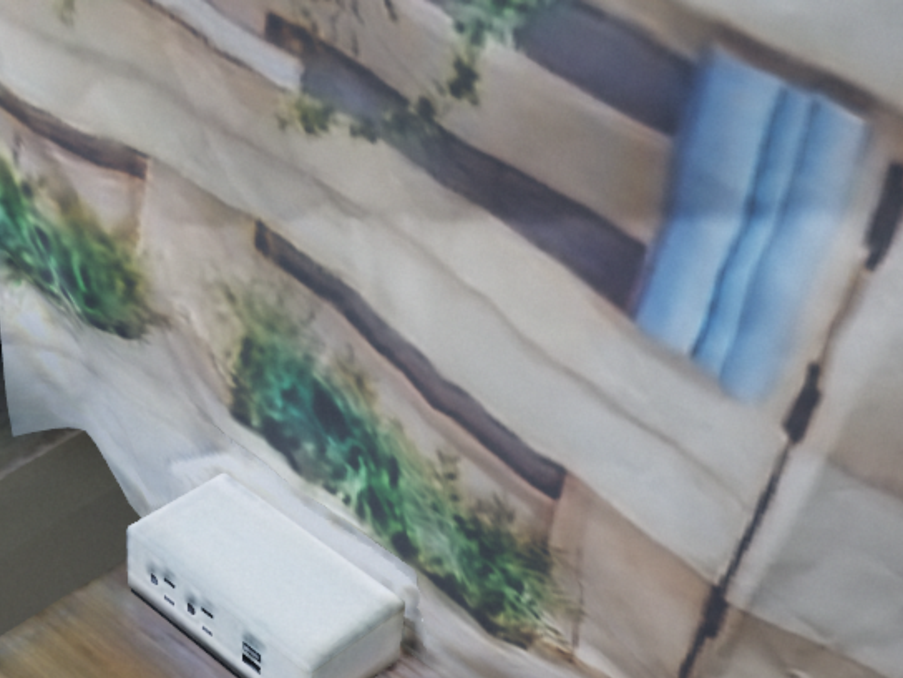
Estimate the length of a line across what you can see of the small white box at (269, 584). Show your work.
Real size ≈ 8.3 cm
Edges: (211, 656), (311, 533)
Size in the image = √((311 - 211)² + (656 - 533)²) = 159 px
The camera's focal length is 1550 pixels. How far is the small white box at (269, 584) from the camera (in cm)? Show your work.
Depth = focal length × real size / size in the image = 1550 × 8.3 / 159 = 80.9 cm
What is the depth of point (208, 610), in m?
0.793
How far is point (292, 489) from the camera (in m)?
0.847
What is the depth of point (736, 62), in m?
0.505
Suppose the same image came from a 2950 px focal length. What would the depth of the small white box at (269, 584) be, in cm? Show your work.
Depth = focal length × real size / size in the image = 2950 × 8.3 / 159 = 154.0 cm
